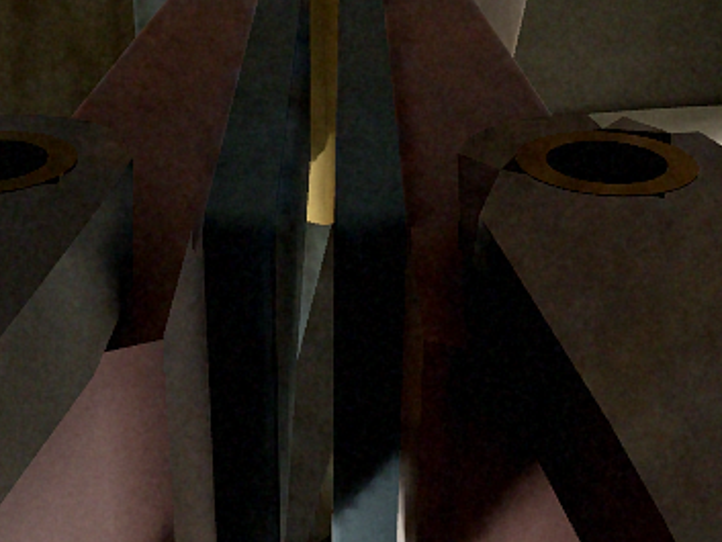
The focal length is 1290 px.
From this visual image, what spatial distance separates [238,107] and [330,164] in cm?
4.7

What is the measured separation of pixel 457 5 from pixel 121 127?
0.097 ft

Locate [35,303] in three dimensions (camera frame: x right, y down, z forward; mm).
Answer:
(-9, 1, 34)

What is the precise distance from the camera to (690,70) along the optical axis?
1153mm

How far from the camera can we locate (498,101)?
6.5 cm

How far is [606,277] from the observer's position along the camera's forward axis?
3.5 cm

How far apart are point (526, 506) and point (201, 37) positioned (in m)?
0.041

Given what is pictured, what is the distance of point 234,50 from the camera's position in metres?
0.074

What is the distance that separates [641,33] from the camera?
114.8cm

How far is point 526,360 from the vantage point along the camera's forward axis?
0.115 feet

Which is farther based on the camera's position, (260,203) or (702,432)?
(260,203)

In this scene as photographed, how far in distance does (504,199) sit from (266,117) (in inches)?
1.06

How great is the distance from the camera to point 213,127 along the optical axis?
62 mm

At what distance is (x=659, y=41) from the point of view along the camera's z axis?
114.8cm

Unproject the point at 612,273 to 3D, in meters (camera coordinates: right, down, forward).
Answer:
(0.007, 0.000, 0.036)

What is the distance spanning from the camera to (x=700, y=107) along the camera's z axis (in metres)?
1.149

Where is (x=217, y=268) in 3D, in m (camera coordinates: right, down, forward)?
(-0.006, 0.000, 0.054)

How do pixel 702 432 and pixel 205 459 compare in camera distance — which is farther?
pixel 205 459

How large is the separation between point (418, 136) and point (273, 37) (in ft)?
0.070

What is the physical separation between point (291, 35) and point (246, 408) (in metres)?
0.030

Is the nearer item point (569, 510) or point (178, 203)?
point (569, 510)
